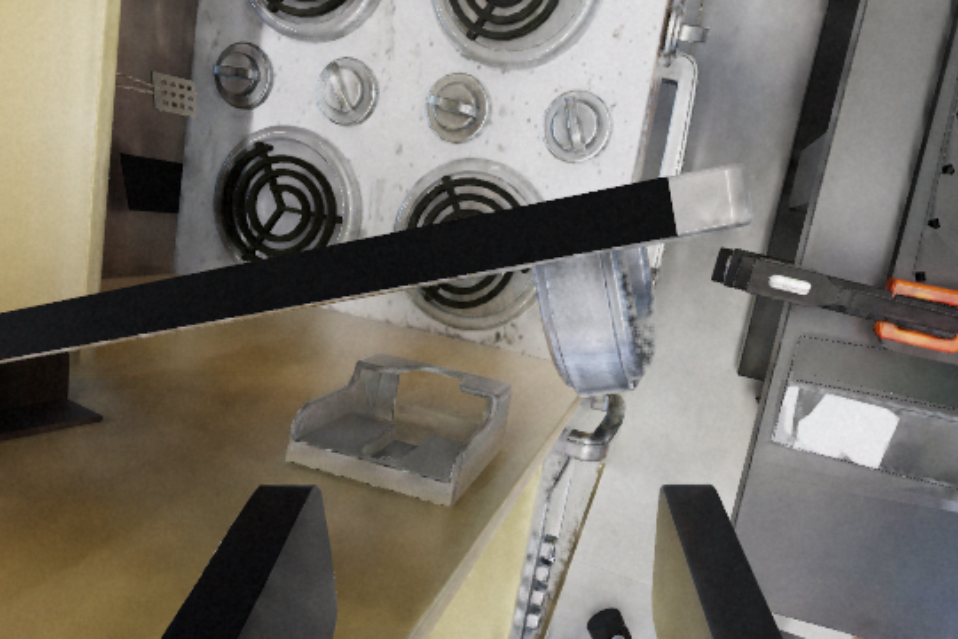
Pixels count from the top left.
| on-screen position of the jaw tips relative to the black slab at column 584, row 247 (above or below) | below |
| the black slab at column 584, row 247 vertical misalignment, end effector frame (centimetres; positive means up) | +3.0 |
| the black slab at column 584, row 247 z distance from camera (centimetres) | 9.9 |
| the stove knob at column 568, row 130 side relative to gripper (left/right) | right |
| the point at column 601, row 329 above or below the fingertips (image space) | above |
